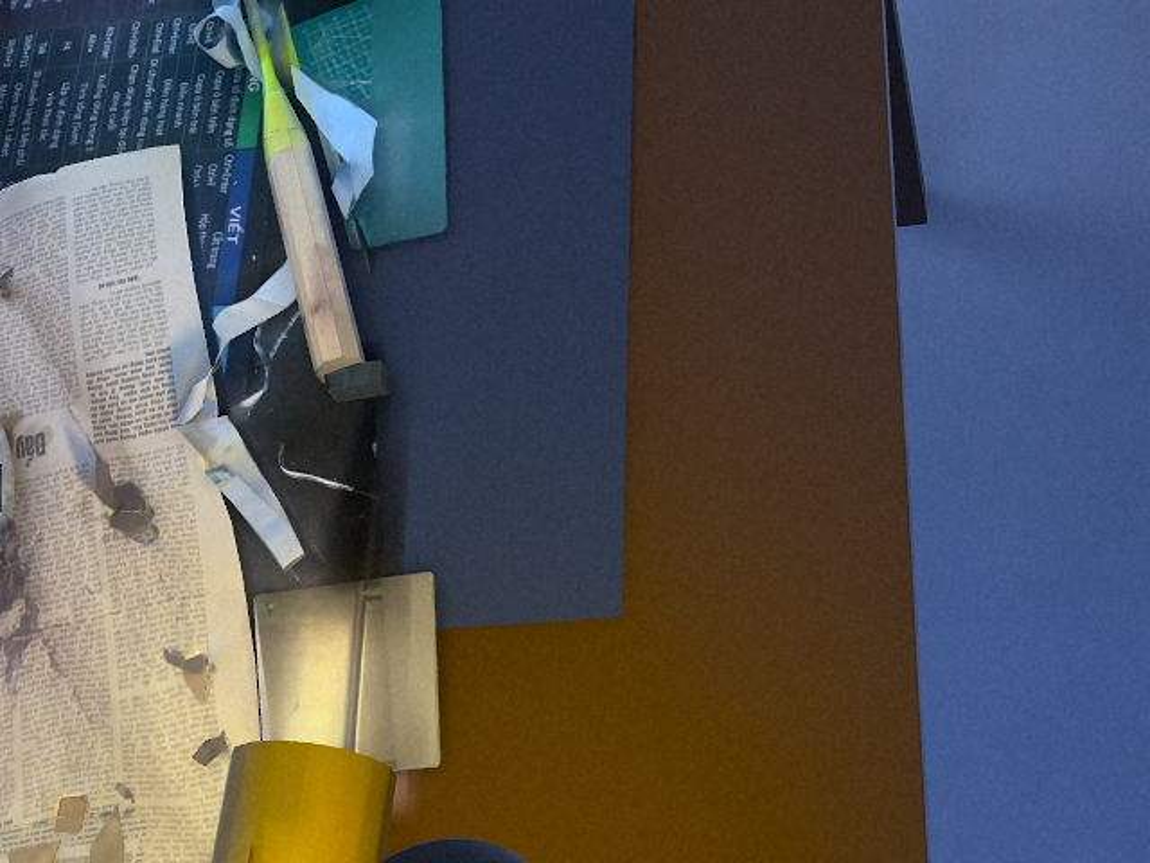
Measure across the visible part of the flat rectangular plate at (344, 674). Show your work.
True span ≈ 10.2 cm
Endpoints: (259, 680), (436, 669)
Span in the image = √((436 − 259)² + (680 − 669)²) = 177 px
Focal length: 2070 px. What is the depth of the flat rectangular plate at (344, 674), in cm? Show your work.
Distance = focal length × true span ÷ span in the image = 2070 × 10.2 ÷ 177 = 119.3 cm
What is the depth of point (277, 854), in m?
1.01
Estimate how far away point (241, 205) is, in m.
1.30
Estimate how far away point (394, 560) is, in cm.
116.6
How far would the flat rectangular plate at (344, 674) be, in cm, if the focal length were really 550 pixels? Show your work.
Distance = focal length × true span ÷ span in the image = 550 × 10.2 ÷ 177 = 31.7 cm
